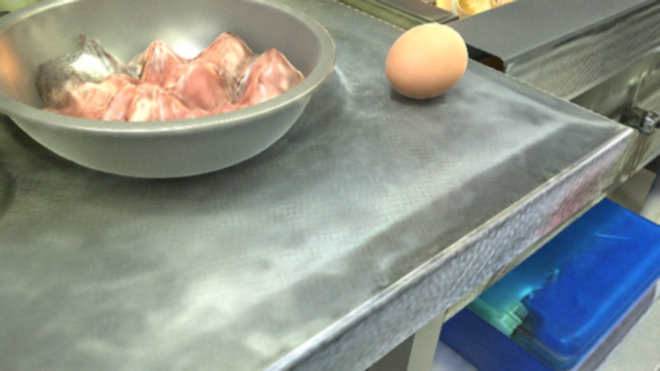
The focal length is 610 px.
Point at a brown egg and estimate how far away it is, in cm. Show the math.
Position in the image: (411, 57)
Endpoints: (385, 61), (467, 61)
Apparent span = 467 - 385 = 82 px
Real span: about 4.8 cm
Depth = focal length * real span / apparent span = 610 * 4.8 / 82 = 35.7 cm
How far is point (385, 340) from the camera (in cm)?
25.8
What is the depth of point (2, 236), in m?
0.25
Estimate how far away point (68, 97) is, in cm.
30.3
